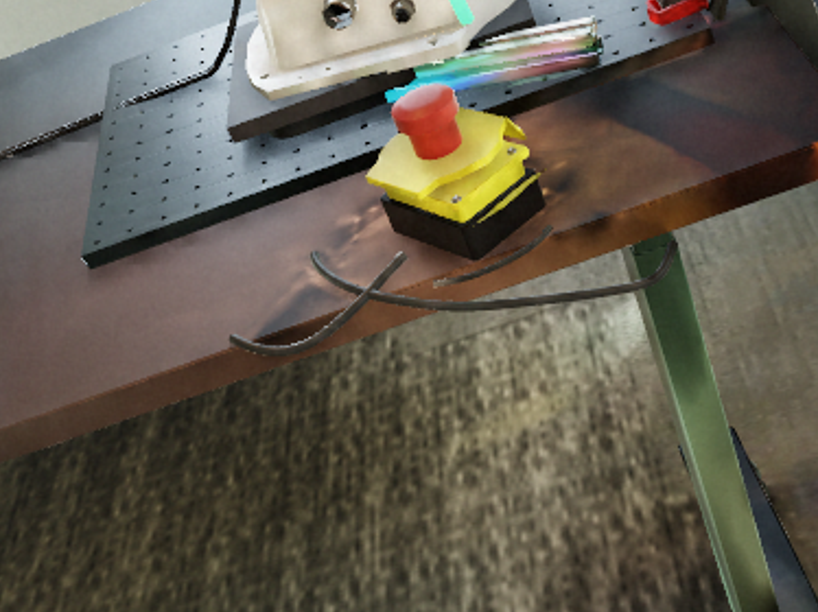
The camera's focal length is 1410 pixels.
[INFO] the stop button at (456,206) grip opening: 10.4 cm
